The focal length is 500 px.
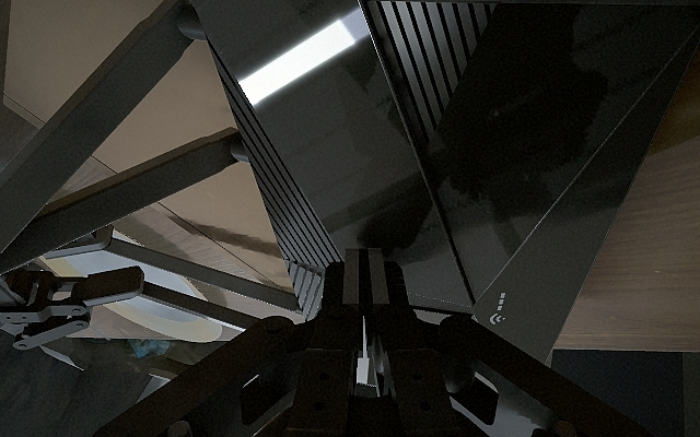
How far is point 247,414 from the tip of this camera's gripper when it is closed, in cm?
6.6

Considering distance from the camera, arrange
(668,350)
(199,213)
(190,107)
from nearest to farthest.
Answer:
(190,107), (199,213), (668,350)

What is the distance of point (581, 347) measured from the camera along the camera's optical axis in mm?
365

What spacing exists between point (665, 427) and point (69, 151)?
0.583 m

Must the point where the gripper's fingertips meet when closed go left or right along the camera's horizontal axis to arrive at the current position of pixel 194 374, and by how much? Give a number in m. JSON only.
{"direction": "left", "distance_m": 0.044}

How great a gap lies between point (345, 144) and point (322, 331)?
0.058 meters

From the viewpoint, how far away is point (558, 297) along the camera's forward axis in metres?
0.200

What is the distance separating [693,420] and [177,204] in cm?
56.8

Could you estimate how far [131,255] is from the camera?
316 millimetres

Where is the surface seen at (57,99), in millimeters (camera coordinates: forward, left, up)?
(263, 153, 62)

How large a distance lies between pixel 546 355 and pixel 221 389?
0.175 metres

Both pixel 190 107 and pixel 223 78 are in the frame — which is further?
pixel 190 107

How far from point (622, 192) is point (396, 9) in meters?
0.088

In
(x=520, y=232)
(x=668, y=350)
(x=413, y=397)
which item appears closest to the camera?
(x=413, y=397)

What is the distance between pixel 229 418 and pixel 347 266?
0.214 feet

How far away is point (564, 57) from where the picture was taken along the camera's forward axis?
0.406 feet

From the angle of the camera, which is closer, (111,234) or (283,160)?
(283,160)

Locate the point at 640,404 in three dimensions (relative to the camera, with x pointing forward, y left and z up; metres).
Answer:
(0.533, -0.309, -0.198)

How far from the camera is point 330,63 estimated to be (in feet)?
0.456

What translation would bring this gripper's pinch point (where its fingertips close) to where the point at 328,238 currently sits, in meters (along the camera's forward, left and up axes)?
(0.017, 0.014, 0.014)

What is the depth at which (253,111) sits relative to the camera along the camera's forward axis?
16.4 cm

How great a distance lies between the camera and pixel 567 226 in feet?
0.544

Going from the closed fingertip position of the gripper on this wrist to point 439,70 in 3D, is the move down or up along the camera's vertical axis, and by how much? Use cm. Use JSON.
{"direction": "up", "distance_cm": 6.3}

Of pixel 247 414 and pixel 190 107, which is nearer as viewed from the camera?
pixel 247 414

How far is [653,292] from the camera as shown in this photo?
0.293 metres

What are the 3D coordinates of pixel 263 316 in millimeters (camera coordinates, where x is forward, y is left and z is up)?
(545, 95, -106)

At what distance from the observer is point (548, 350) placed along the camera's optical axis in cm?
23.7
